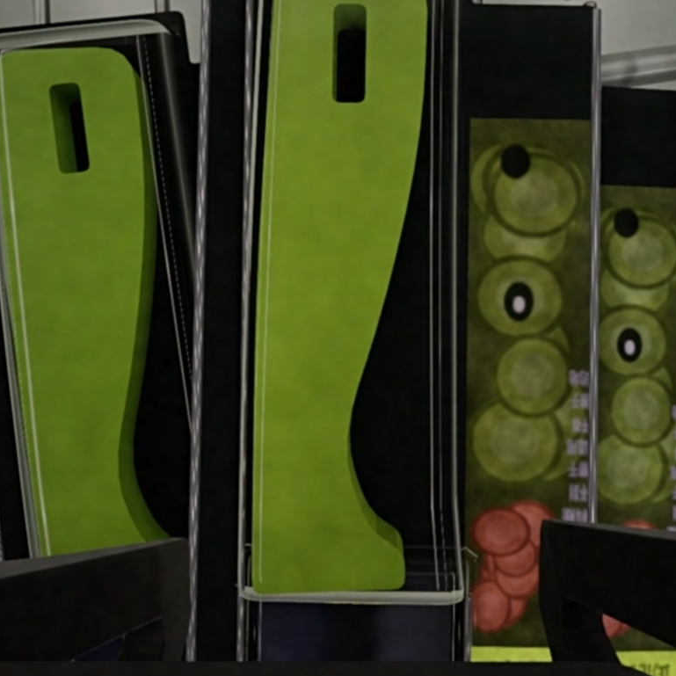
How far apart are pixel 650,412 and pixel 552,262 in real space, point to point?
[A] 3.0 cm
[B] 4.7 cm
[B]
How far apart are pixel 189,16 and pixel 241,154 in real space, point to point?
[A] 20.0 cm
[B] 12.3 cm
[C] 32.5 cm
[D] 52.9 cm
[D]
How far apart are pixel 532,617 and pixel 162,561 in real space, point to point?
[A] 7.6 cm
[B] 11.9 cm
[A]
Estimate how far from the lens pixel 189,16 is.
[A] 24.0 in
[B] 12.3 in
[A]
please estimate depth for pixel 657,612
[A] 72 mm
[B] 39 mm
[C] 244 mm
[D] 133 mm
[A]
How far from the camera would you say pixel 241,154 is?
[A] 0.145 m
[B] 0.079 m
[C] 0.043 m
[A]
